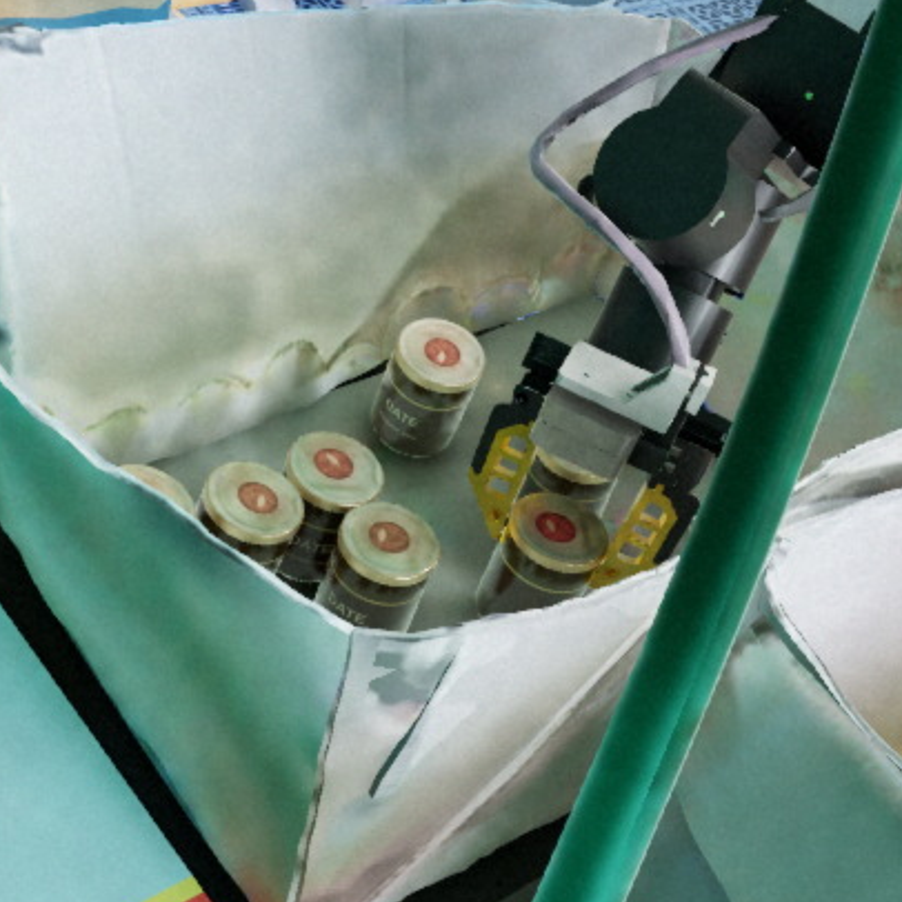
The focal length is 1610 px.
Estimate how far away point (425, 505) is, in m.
0.869
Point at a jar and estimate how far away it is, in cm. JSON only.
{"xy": [421, 385], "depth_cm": 84.0}
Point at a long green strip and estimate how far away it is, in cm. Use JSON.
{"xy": [836, 283], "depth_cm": 18.8}
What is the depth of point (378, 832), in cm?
60.4
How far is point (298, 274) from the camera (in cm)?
84.7
